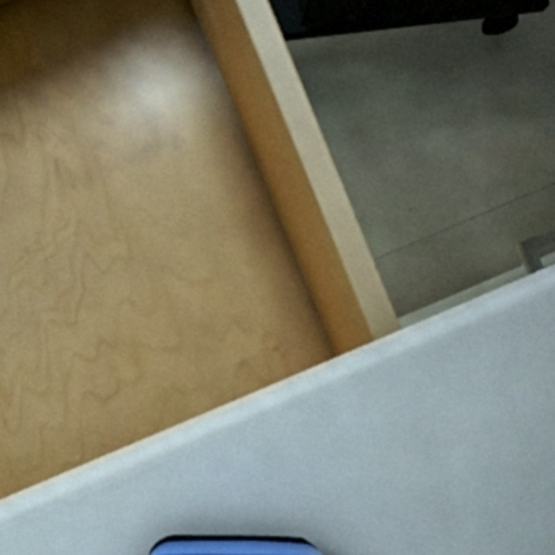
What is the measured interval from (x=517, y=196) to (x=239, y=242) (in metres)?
0.85

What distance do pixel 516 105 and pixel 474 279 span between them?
10.31 inches

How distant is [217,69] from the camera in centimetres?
38.6

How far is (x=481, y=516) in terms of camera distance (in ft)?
0.68

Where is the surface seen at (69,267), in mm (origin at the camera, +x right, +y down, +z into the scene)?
(-109, -4, 365)

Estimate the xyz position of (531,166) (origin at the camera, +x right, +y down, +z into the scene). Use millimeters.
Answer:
(373, -155, 1141)

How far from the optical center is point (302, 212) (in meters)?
0.32

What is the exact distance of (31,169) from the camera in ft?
1.21

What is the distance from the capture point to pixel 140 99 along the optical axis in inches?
14.97

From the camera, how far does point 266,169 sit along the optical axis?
1.197 ft

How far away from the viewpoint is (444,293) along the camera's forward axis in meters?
1.10

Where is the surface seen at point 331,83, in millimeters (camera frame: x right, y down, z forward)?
(75, -278, 1128)

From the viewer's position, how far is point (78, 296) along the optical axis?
1.193 ft

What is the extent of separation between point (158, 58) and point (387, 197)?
0.76 m

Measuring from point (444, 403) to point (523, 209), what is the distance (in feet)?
3.22

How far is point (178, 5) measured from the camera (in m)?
0.39

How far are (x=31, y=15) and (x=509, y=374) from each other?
0.30 meters
